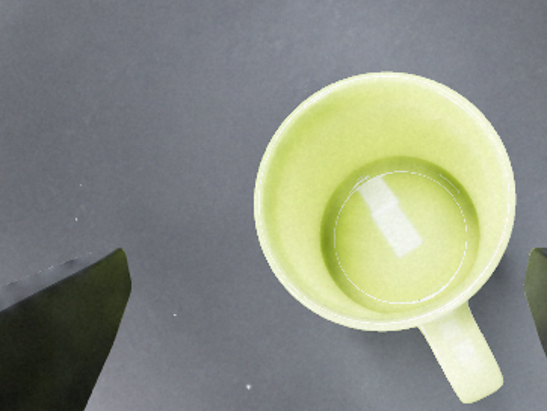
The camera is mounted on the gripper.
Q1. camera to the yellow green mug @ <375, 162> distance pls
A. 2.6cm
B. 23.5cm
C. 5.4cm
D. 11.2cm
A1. B. 23.5cm

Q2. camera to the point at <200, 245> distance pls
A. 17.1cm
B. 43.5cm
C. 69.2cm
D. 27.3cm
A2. D. 27.3cm

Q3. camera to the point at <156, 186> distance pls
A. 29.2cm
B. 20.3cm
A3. A. 29.2cm

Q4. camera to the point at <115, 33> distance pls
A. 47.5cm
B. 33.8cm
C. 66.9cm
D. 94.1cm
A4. B. 33.8cm

